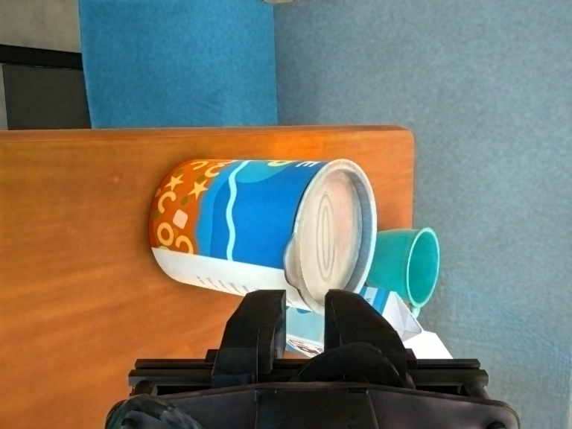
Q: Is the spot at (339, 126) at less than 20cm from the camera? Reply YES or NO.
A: NO
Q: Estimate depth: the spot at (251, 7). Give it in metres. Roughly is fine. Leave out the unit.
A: 0.58
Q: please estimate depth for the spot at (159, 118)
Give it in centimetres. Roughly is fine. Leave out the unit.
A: 49
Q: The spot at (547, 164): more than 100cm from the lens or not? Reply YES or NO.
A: NO
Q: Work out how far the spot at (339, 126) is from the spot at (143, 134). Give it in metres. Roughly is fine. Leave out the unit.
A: 0.18
